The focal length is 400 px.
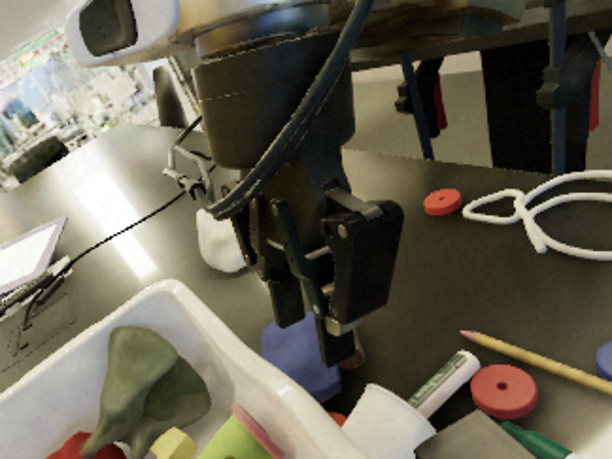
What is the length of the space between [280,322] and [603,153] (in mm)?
1835

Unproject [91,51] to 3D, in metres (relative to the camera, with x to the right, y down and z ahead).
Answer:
(-0.101, -0.080, 0.184)

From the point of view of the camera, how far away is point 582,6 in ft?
1.76

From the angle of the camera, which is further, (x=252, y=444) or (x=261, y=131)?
(x=252, y=444)

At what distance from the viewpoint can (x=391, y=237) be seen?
18.2 cm

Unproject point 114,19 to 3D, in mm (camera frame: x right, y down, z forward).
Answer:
(-86, -89, 178)

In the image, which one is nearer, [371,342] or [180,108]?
[371,342]

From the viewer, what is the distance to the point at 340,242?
6.97 inches

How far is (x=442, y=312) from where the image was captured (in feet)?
1.18

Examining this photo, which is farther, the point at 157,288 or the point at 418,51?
the point at 418,51

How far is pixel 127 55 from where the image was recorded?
184 millimetres

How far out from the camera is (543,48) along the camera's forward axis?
669mm

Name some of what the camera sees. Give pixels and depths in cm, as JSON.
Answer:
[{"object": "tablet", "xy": [34, 246], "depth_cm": 94.3}]

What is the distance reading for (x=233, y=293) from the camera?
50.1 cm

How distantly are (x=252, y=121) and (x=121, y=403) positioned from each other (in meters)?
0.26

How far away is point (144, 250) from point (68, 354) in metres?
0.44

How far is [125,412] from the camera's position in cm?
29.5

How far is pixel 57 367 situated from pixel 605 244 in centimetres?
47.6
